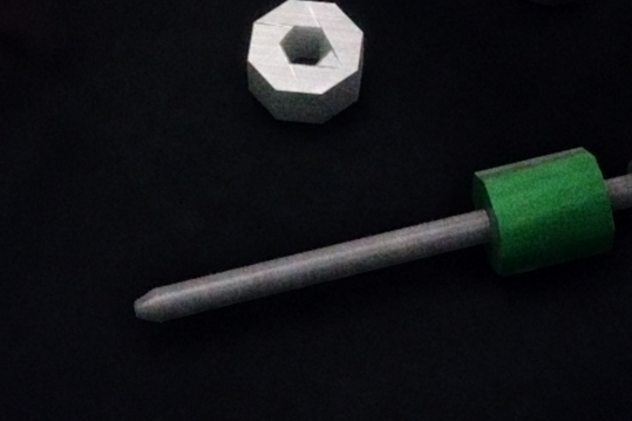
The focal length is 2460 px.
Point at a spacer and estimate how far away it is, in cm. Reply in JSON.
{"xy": [290, 42], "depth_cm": 48.9}
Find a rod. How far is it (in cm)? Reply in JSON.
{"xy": [524, 204], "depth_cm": 45.7}
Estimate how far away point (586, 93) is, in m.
0.49
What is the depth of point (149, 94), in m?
0.49
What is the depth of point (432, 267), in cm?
47.1
